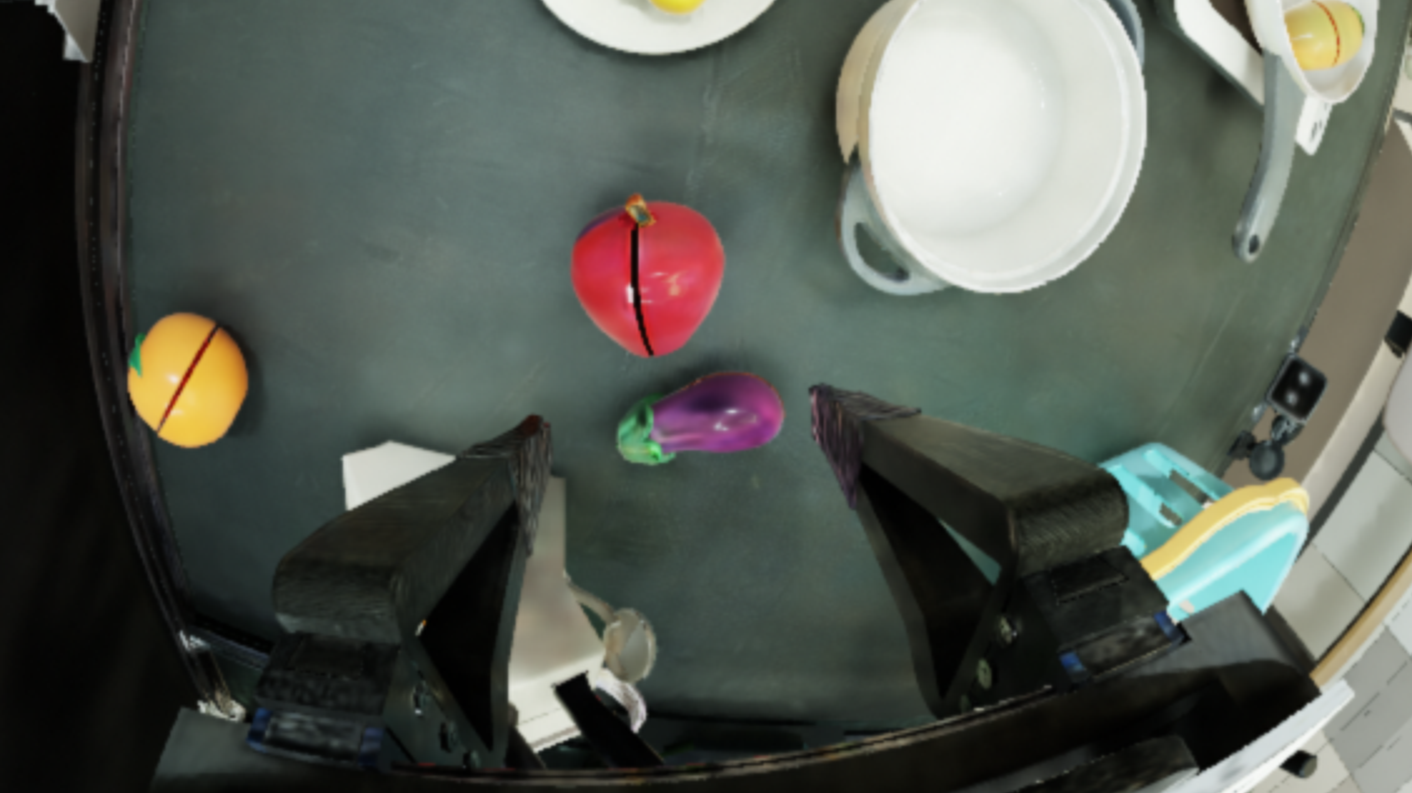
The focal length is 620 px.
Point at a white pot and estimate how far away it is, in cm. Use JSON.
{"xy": [952, 186], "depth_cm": 24.1}
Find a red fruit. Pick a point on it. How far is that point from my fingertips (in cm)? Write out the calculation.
Where the fingertips would meet: at (679, 416), depth ~ 14.6 cm
Red fruit: at (684, 283), depth ~ 19.7 cm
Ahead = object depth - fingertip depth = 19.7 - 14.6 = 5.1 cm
Right of the fingertips ~ 0.0 cm
Down from the fingertips ~ -3.5 cm
Distance = sqrt(ahead**2 + right**2 + down**2) = sqrt(5.1**2 + 0.0**2 + (-3.5)**2) = 6.2 cm
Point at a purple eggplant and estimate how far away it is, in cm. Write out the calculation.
Pixel: (654, 421)
Edges: (618, 429), (783, 402)
Size in pixels = sqrt((783 - 618)**2 + (429 - 402)**2) = 167 px
Actual size ~ 6.9 cm
Distance = focal length * actual size / size in pixels = 620 * 6.9 / 167 = 25.6 cm
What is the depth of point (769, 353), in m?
0.270
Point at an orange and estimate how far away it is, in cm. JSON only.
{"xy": [221, 361], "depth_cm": 20.9}
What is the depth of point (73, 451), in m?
0.202
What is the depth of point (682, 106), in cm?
22.0
